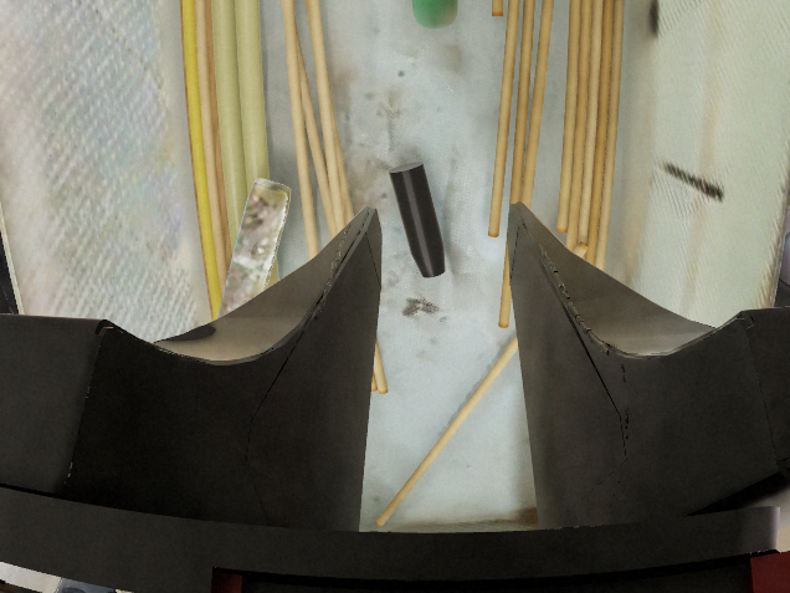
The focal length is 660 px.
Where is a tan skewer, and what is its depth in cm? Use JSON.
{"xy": [321, 162], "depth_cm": 19.2}
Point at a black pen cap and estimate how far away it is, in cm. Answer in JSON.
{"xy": [417, 204], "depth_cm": 18.7}
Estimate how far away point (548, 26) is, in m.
0.183
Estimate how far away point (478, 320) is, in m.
0.210
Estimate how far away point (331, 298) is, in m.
0.098
